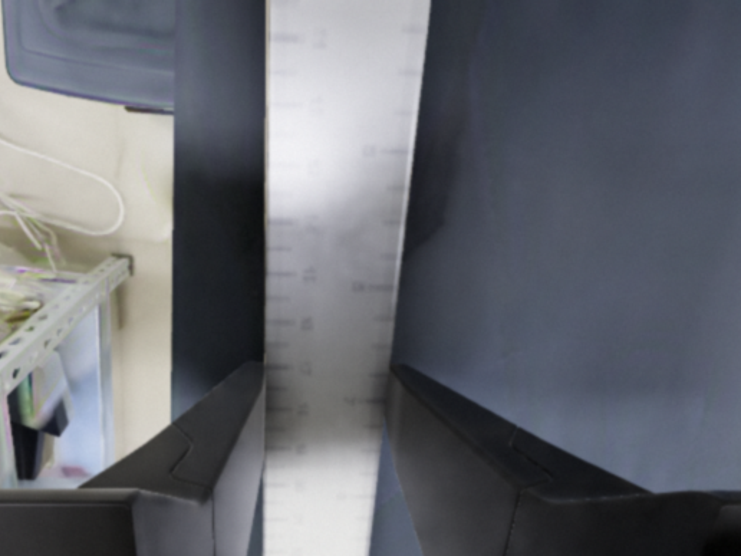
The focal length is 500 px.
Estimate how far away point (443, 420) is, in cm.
7.8
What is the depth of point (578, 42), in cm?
10.7
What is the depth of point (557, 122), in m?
0.11
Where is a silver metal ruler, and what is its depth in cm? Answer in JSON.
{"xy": [359, 49], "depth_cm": 8.3}
